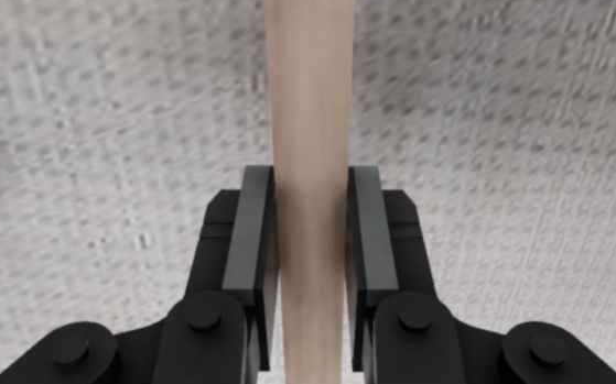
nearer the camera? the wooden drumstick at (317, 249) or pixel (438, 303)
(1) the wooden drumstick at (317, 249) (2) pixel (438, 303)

(2)

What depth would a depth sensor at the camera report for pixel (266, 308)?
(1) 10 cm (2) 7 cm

(1)

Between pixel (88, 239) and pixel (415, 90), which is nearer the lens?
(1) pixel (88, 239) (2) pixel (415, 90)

(2)

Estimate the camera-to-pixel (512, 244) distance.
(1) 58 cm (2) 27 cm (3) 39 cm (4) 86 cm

(2)

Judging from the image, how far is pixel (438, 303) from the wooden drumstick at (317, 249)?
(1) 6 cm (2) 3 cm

(2)

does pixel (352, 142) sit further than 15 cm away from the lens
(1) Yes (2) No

(1)

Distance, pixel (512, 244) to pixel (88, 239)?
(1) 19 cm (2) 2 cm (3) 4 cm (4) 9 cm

(1)

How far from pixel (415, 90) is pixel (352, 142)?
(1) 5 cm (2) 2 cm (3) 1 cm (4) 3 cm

(4)

